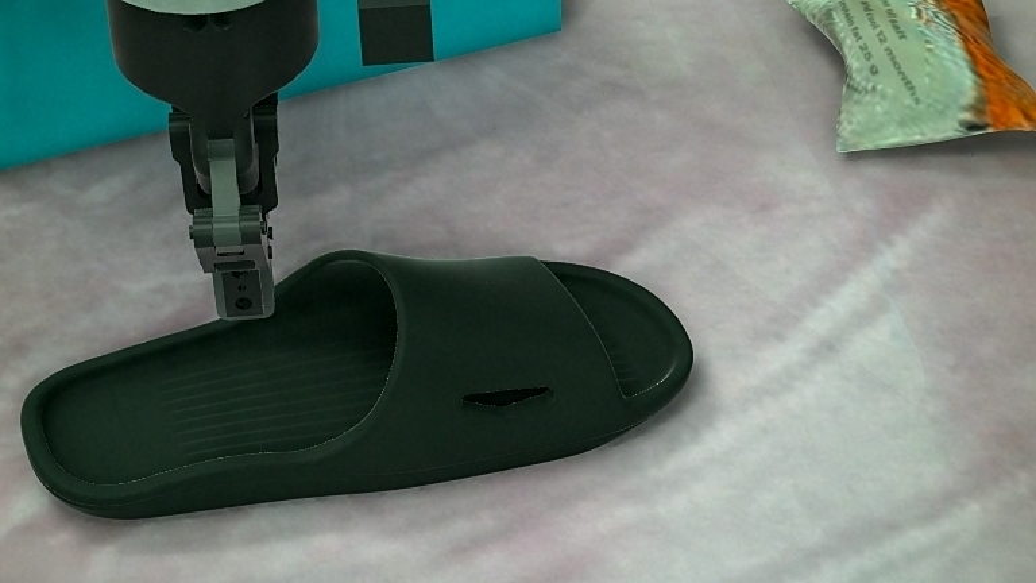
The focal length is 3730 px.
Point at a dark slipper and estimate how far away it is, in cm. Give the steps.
Location: (452, 389)
Endpoints: (21, 409), (687, 333)
Size in the image = √((687 - 21)² + (409 - 333)²) = 670 px
Real size ≈ 27.8 cm
Depth = focal length · real size / size in the image = 3730 · 27.8 / 670 = 154.8 cm
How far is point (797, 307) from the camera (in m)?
1.599
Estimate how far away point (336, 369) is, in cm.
153.5
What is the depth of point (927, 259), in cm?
162.6
